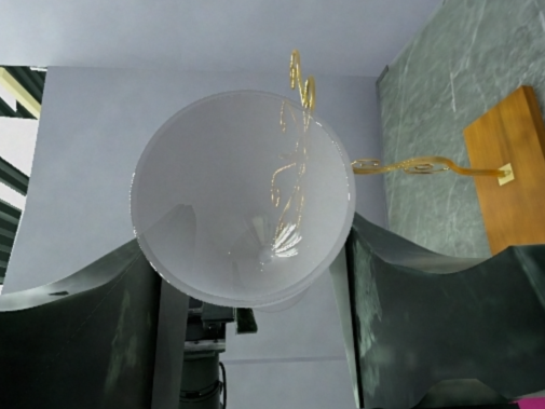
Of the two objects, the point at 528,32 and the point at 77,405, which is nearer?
the point at 77,405

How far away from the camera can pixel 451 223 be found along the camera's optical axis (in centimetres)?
63.6

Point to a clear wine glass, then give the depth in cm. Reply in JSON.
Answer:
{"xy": [257, 199], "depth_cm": 16.5}

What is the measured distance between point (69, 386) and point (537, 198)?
0.535 meters

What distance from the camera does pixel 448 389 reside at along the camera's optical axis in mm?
60

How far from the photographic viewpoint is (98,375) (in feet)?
0.239

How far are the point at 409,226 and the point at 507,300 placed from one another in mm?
789

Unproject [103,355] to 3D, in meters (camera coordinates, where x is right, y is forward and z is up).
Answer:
(-0.036, 0.075, -0.032)

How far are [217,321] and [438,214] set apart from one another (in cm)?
47.8

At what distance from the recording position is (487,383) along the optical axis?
0.142 ft

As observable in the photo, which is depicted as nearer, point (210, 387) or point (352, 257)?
point (352, 257)

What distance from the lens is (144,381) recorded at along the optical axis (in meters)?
0.096

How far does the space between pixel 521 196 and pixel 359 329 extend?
1.553 feet

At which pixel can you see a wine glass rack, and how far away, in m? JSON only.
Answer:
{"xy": [502, 176], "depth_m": 0.492}

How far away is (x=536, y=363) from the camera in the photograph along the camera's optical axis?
3.5cm

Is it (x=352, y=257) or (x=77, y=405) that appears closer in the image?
(x=77, y=405)

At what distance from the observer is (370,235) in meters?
0.098

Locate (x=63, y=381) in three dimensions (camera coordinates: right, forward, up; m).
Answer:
(-0.037, 0.061, -0.031)

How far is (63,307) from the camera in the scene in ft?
0.202
